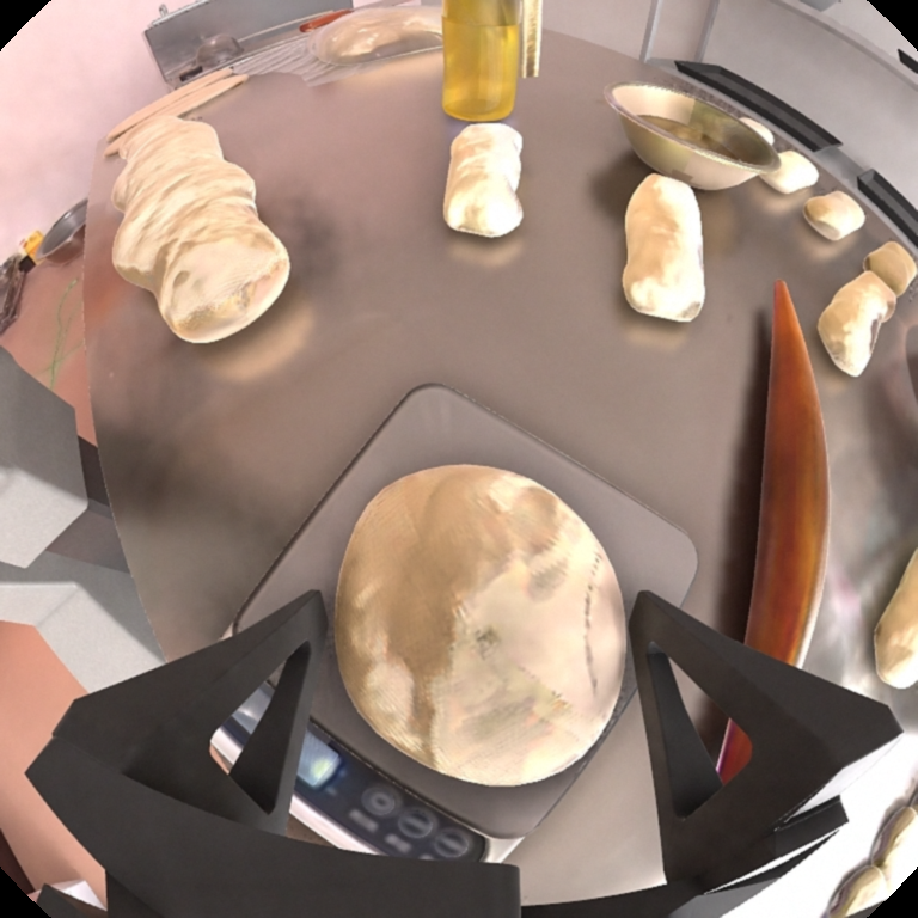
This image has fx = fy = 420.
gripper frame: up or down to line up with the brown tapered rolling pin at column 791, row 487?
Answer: up
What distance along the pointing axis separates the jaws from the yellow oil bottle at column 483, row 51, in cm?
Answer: 26.2 cm
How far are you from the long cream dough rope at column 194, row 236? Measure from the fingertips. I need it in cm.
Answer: 24.3 cm
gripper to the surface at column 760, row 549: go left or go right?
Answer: right
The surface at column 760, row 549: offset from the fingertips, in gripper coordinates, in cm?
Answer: right: 12.3 cm, down: 1.1 cm and forward: 3.9 cm
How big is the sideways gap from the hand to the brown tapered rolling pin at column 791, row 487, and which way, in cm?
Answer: right: 13.4 cm
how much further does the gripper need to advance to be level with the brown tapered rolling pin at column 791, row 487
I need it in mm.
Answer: 45 mm
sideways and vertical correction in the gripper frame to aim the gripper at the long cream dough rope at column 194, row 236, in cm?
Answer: left: 16.2 cm and up: 12.5 cm
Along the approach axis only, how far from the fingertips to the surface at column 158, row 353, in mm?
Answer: 125 mm
